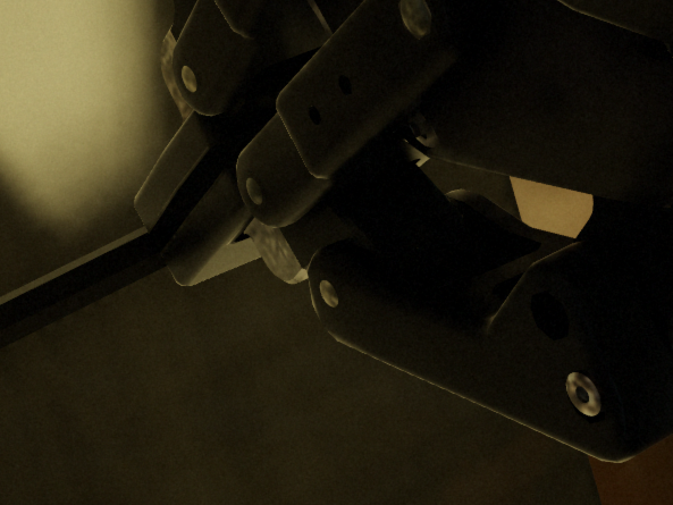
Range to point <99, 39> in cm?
about 32.4 centimetres
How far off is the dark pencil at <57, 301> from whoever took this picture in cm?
about 25.2 centimetres
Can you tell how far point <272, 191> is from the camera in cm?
about 21.2 centimetres
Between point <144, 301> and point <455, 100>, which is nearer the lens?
point <455, 100>
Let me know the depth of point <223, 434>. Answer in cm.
about 30.7 centimetres
